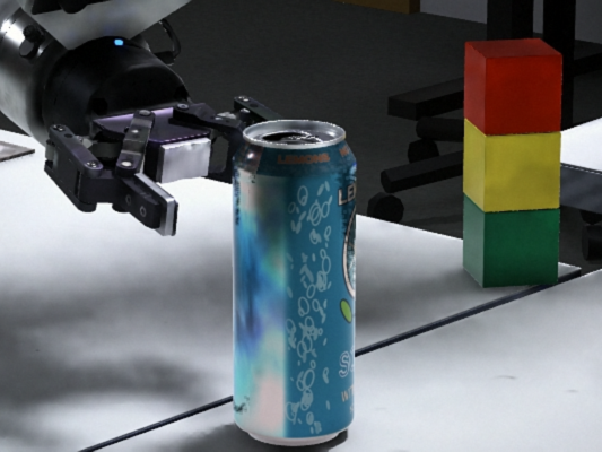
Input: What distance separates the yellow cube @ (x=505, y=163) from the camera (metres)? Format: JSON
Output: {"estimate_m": 1.79}
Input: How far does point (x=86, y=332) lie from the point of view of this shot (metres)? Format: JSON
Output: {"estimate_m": 1.73}
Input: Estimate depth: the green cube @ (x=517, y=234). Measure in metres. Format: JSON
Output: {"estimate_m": 1.81}
